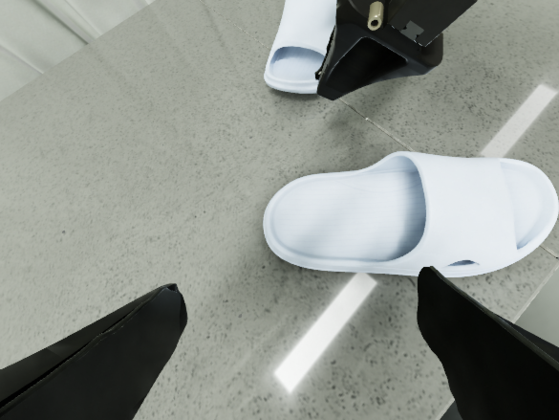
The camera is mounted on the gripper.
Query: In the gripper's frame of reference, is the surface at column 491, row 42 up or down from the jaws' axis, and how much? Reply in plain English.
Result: For the arm to point straight at the surface at column 491, row 42, its up/down shift in the gripper's own frame is 17.5 centimetres up.
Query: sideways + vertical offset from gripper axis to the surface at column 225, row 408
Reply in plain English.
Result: Aligning the claw with the surface at column 225, row 408 in the tool frame takes 6.3 centimetres to the left and 14.4 centimetres down.
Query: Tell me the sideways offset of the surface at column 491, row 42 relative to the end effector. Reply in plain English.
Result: I need to move sideways to line up with the surface at column 491, row 42, and the move is 22.1 centimetres to the right.
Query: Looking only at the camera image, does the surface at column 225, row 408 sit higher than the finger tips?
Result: No.
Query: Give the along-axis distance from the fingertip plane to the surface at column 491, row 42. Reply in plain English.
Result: Looking down the gripper's axis, the fingertips are behind the surface at column 491, row 42 by 21.2 centimetres.
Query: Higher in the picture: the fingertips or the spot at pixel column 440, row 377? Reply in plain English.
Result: The fingertips are higher in the picture.
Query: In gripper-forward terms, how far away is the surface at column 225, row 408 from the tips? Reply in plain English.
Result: Measured along the approach axis, the fingertips are short of the surface at column 225, row 408 by 4.4 centimetres.
